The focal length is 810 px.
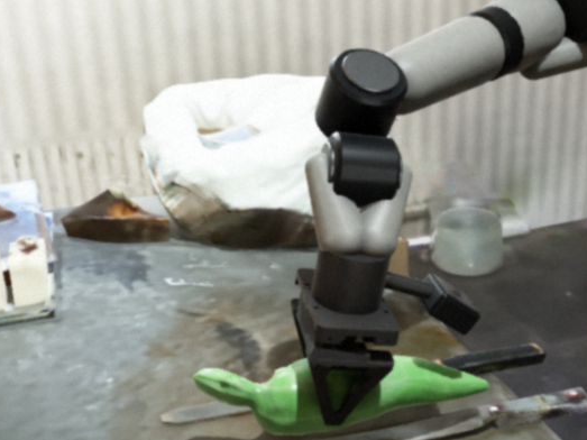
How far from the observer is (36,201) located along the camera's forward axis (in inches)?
49.47

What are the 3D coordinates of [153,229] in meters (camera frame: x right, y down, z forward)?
(-0.199, 0.014, 1.155)

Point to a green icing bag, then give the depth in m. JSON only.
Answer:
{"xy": [411, 386], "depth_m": 0.667}

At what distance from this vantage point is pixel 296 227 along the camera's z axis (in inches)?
42.77

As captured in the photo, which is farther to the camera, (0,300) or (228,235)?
(228,235)

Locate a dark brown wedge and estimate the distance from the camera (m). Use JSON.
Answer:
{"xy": [135, 221], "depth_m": 1.150}

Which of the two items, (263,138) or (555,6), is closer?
(555,6)

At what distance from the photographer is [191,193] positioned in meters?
1.10

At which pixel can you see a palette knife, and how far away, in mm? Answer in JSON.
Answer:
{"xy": [508, 355], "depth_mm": 805}

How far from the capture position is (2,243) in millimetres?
1104

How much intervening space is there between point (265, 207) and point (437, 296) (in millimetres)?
449

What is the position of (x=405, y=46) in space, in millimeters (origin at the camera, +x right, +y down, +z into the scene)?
(93, -144, 671)

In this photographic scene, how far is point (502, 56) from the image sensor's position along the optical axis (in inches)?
27.78

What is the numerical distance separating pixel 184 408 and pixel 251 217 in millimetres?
356

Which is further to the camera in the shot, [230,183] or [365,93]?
[230,183]

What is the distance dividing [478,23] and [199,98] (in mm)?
646

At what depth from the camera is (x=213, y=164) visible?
1.07m

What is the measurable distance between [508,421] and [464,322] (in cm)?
13.3

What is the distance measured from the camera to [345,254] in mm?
611

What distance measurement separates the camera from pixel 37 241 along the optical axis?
1004mm

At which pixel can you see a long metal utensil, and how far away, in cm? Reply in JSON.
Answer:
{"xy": [556, 400], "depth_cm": 73.1}
